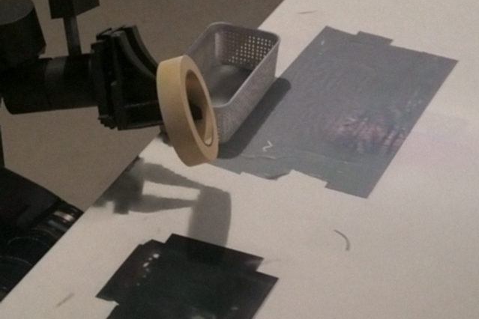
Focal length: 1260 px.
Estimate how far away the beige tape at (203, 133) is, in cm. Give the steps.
Physical span ≈ 10.8 cm
Edges: (173, 58), (200, 164)
Span in the image = √((200 − 173)² + (164 − 58)²) = 109 px
Depth = focal length × physical span / span in the image = 1260 × 10.8 / 109 = 124.8 cm
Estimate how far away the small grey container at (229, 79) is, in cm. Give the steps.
Physical span ≈ 10.6 cm
Edges: (189, 44), (260, 100)
Span in the image = √((260 − 189)² + (100 − 44)²) = 90 px
Depth = focal length × physical span / span in the image = 1260 × 10.6 / 90 = 148.4 cm
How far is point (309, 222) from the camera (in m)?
1.304
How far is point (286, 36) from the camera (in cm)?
163.3
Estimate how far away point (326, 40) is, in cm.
162.7
